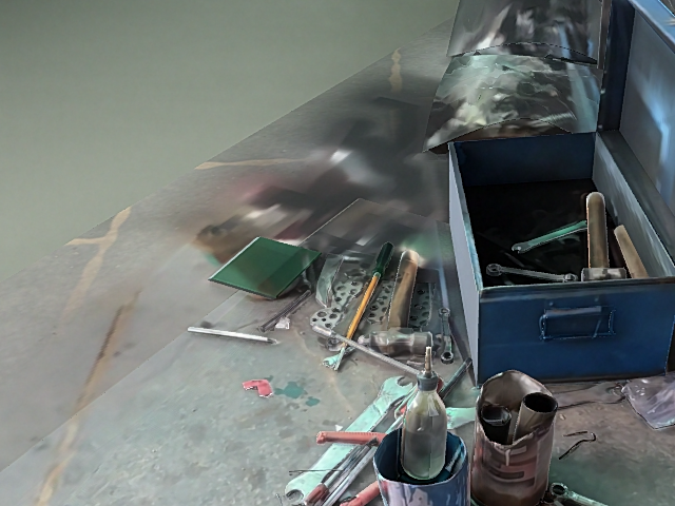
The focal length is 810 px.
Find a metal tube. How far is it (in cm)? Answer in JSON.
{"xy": [529, 419], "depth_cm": 93.5}
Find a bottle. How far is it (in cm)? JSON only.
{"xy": [431, 426], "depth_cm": 92.4}
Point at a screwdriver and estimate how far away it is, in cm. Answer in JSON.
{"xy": [384, 263], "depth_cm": 144.5}
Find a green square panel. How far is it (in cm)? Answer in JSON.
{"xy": [278, 263], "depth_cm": 145.9}
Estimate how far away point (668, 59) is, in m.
1.192
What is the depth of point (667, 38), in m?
1.097
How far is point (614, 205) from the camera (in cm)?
136.9
